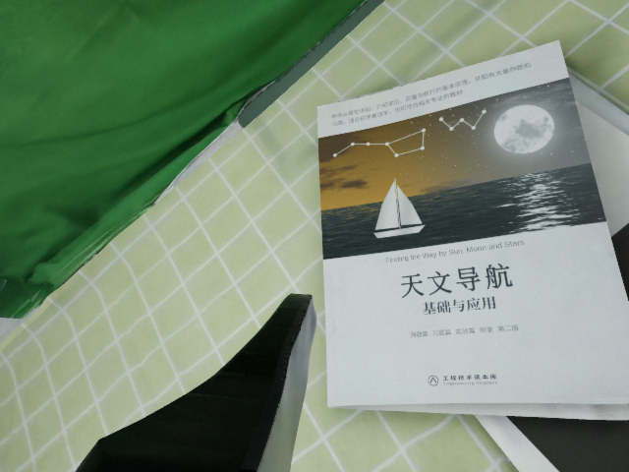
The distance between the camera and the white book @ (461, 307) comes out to 11 inches.
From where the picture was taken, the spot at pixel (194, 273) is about 16 inches away.
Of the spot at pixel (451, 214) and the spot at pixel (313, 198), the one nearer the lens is the spot at pixel (451, 214).
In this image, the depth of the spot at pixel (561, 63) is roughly 11 inches.
